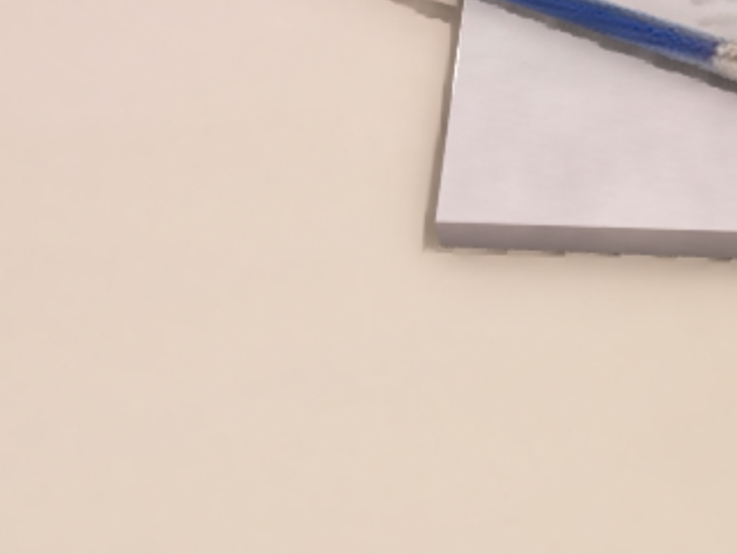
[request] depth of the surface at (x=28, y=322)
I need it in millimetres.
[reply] 207
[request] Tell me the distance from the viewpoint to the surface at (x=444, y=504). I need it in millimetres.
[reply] 166
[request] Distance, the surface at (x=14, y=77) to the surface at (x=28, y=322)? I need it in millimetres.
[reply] 90
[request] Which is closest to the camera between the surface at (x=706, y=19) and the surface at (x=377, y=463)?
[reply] surface at (x=377, y=463)
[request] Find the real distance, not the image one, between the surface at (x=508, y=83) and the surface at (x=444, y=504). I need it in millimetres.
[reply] 92
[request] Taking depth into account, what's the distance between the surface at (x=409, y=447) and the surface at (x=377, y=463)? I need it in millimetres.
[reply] 6
